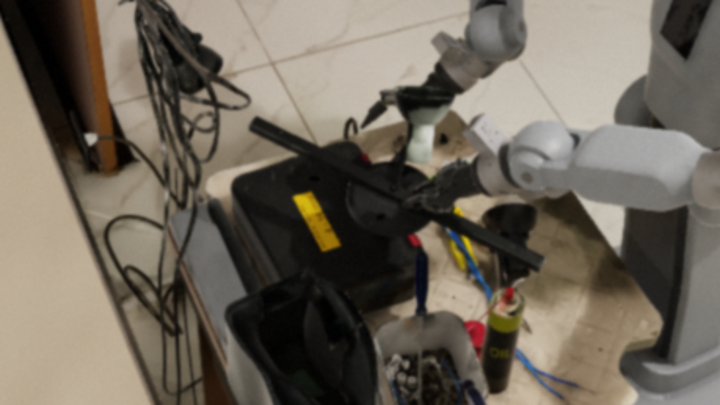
How far apart are pixel [559, 332] and the spray can located at [512, 300] in real space, point to point?
Options: 0.14 m | 0.27 m | 0.04 m | 0.08 m
0.27 m
Would you say pixel [650, 383] is behind the black cable located at [196, 162], depth-wise, from the camera's view?
Options: Yes | No
Yes
What's the z-distance of the black bag located at [303, 322] from the camera?
Options: 1.25 m | 2.32 m | 4.32 m
2.32 m
Which of the spray can located at [512, 300] and pixel [610, 261] is the camera farther from?
Options: pixel [610, 261] | the spray can located at [512, 300]
pixel [610, 261]
